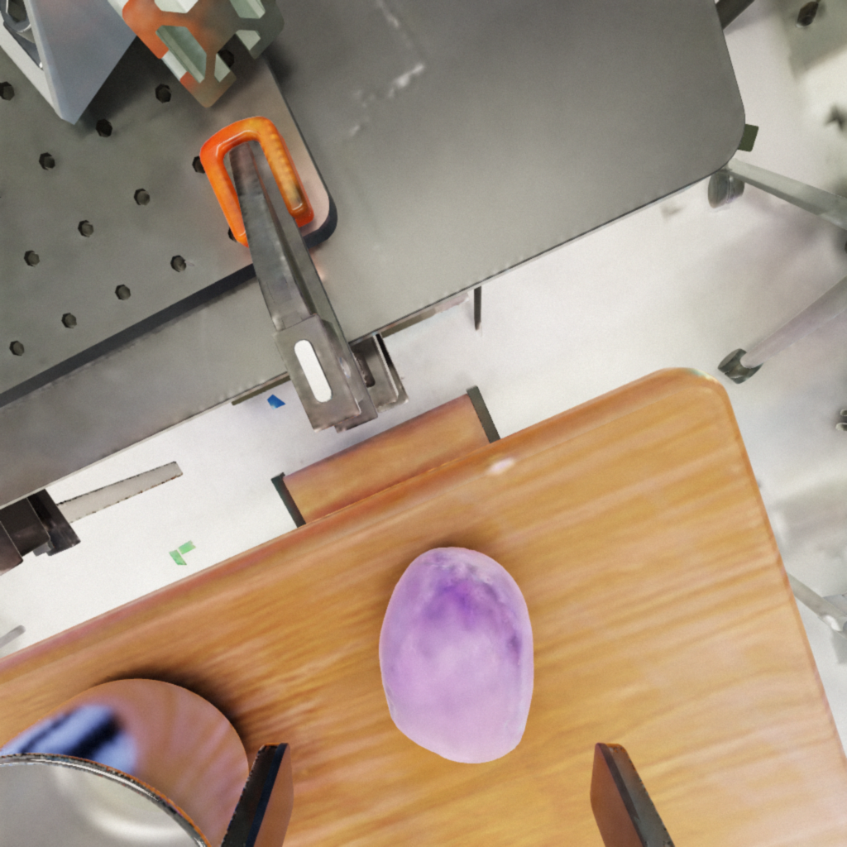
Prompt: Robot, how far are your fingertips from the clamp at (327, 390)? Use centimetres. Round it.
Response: 11 centimetres from the fingertips.

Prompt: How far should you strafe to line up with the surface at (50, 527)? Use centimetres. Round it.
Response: 27 centimetres to the left.

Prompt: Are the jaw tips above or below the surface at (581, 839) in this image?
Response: The jaw tips appear above the surface at (581, 839) in the image.

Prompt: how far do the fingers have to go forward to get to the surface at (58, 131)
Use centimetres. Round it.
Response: I'd say 6 centimetres.

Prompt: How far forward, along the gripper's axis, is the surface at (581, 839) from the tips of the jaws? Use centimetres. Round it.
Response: 6 centimetres or so.

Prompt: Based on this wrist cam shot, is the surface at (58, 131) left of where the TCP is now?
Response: Yes.

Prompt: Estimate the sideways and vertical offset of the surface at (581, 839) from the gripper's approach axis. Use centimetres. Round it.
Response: It's 7 centimetres to the right and 13 centimetres down.

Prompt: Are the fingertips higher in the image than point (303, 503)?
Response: No.

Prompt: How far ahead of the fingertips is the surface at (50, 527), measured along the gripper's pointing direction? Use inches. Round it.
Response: Still 6 inches.

